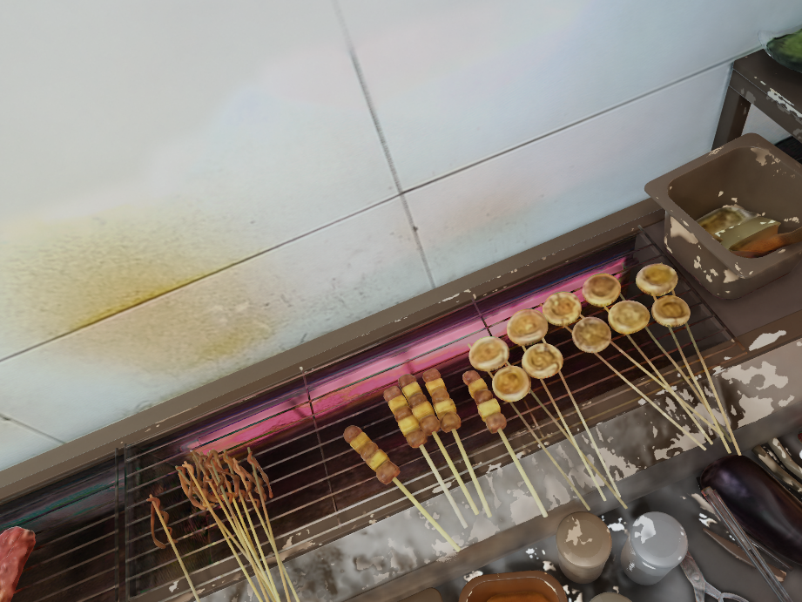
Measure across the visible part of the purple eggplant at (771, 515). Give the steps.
Real size ≈ 7.3 cm
Edges: (753, 536), (791, 494)
Size in pixels = √((791 − 753)² + (536 − 494)²) = 57 px
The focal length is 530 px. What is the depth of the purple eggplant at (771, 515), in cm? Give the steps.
Depth = focal length × real size / size in pixels = 530 × 7.3 / 57 = 67.9 cm
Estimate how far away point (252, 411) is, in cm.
74.5
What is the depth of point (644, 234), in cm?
71.2
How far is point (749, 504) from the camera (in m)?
0.69
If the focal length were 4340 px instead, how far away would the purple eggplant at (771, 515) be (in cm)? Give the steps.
Depth = focal length × real size / size in pixels = 4340 × 7.3 / 57 = 555.8 cm
